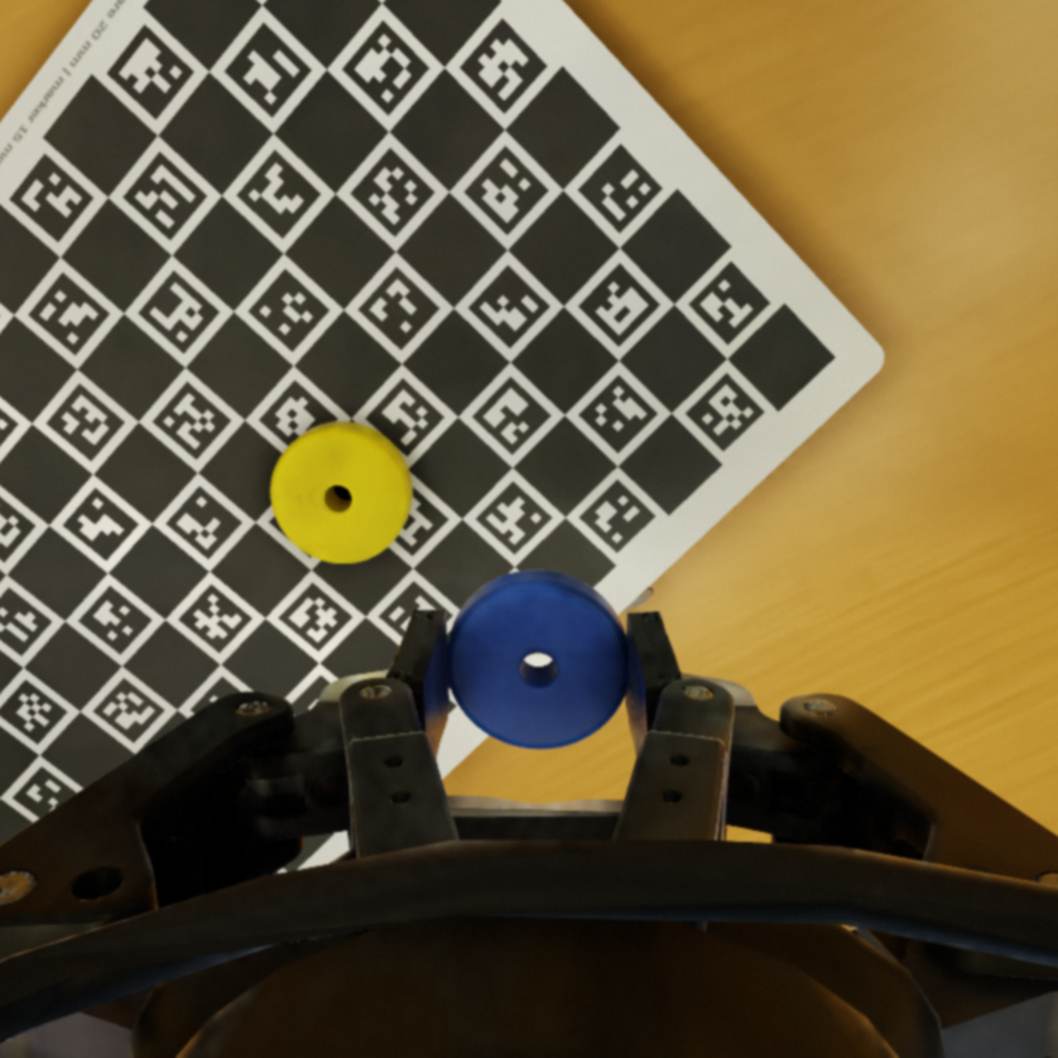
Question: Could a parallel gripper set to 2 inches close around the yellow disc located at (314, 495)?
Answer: yep

